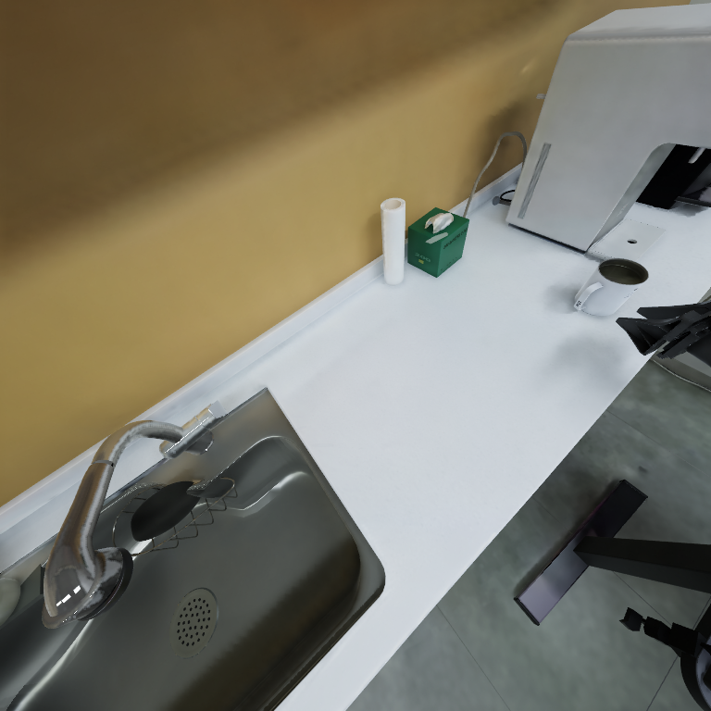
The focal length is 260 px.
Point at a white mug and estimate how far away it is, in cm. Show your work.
Location: (595, 297)
Edge pixels: (593, 271), (624, 302)
Apparent size = sqrt((624 - 593)**2 + (302 - 271)**2) = 44 px
Actual size ~ 9.3 cm
Depth = focal length * actual size / apparent size = 260 * 9.3 / 44 = 55.0 cm
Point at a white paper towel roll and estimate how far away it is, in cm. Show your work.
Location: (391, 259)
Edge pixels: (392, 198), (392, 286)
Apparent size = 286 - 198 = 88 px
Actual size ~ 22.2 cm
Depth = focal length * actual size / apparent size = 260 * 22.2 / 88 = 65.6 cm
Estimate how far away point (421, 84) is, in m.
0.525
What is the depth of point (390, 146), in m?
0.566
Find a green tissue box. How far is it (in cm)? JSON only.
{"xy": [440, 243], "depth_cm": 65.1}
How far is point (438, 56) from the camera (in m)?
0.512
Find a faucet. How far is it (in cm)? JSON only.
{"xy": [95, 575], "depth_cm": 26.9}
